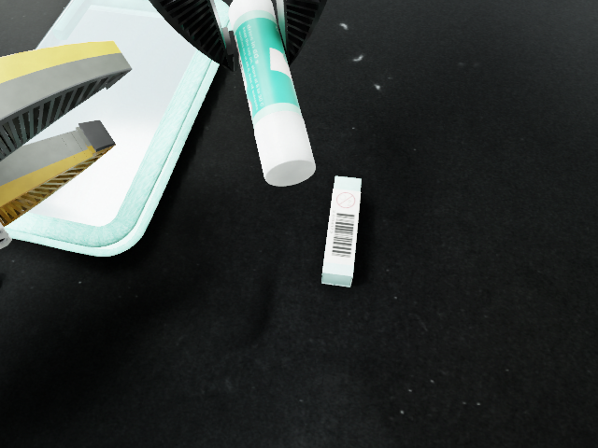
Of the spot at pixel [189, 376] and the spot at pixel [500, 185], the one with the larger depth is the spot at pixel [500, 185].
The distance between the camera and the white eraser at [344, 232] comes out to 23.6 cm.
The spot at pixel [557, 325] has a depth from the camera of 22.6 cm.
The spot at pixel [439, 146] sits 28.1 cm from the camera.
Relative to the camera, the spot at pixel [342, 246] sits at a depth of 23.2 cm.
